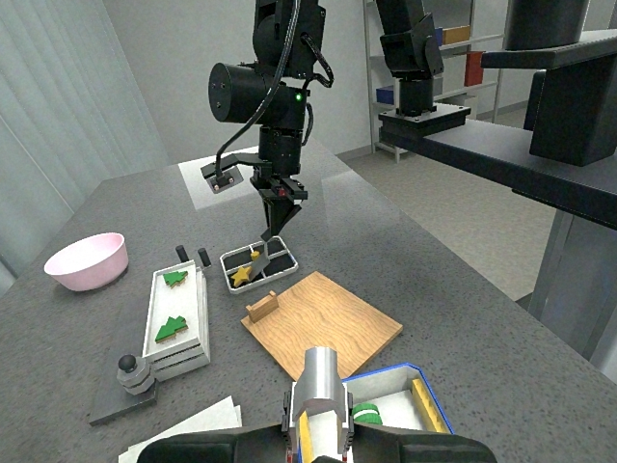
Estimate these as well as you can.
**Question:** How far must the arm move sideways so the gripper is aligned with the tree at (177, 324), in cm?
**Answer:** left 16.8

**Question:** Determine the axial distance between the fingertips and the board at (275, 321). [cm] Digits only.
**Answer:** 23.9

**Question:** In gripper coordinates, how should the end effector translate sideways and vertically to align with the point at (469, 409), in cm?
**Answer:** right 13.7 / down 4.4

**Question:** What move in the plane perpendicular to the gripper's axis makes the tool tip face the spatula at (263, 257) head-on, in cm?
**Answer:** left 9.1 / up 10.7

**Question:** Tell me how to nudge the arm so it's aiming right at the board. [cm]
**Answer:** left 5.9 / up 2.0

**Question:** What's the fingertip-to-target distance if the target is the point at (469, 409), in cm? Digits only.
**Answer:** 19.6

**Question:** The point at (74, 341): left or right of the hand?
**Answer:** left

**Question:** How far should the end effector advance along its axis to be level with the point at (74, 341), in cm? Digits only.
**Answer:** 27.5

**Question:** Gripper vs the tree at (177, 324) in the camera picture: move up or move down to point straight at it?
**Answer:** up

